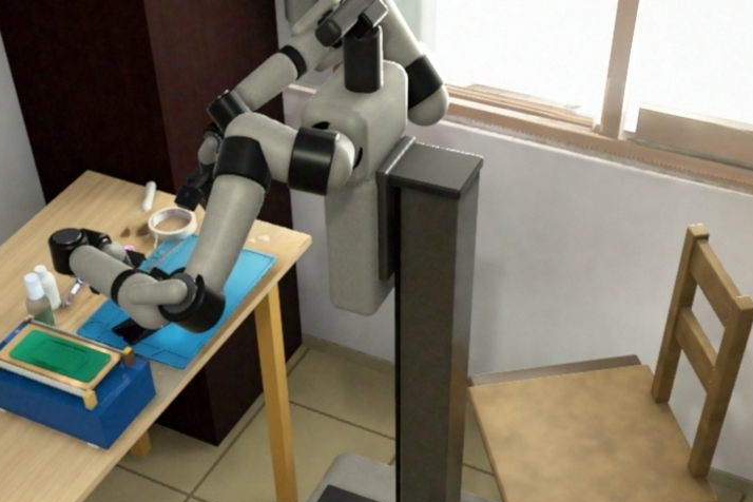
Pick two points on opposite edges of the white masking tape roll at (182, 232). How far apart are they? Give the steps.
Physical size ~ 10.1 cm
Edges: (148, 224), (196, 224)
Size in pixels = 196 - 148 = 48 px
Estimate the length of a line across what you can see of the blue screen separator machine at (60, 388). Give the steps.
Physical size ~ 17.0 cm
Edges: (46, 426), (82, 336)
Size in pixels = sqrt((82 - 46)**2 + (426 - 336)**2) = 97 px
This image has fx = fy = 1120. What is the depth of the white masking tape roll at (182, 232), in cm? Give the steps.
Distance = focal length * physical size / size in pixels = 1120 * 10.1 / 48 = 235.7 cm
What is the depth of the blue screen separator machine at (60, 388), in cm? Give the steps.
Distance = focal length * physical size / size in pixels = 1120 * 17.0 / 97 = 196.3 cm
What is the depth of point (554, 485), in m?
2.184
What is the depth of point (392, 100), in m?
1.771
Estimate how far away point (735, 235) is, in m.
2.382
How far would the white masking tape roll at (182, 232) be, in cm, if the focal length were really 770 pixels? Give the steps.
Distance = focal length * physical size / size in pixels = 770 * 10.1 / 48 = 162.0 cm
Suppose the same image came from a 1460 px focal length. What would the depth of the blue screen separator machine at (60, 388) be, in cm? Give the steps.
Distance = focal length * physical size / size in pixels = 1460 * 17.0 / 97 = 255.9 cm
